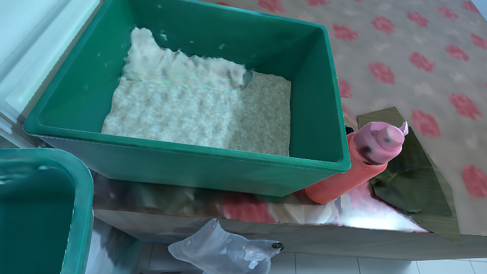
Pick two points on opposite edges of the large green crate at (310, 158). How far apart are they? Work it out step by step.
Actual size ~ 46.9 cm
Edge pixels: (52, 78), (342, 109)
Apparent size = sqrt((342 - 52)**2 + (109 - 78)**2) = 292 px
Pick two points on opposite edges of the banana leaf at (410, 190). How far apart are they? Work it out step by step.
Actual size ~ 11.4 cm
Edge pixels: (407, 171), (414, 212)
Apparent size = sqrt((414 - 407)**2 + (212 - 171)**2) = 42 px
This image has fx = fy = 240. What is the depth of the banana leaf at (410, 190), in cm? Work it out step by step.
Distance from the camera = focal length * actual size / apparent size = 240 * 11.4 / 42 = 65.1 cm
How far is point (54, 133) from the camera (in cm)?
31.5
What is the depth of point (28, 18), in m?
0.330
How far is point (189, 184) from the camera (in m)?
0.532
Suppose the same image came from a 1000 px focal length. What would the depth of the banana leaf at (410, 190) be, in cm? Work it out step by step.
Distance from the camera = focal length * actual size / apparent size = 1000 * 11.4 / 42 = 271.4 cm
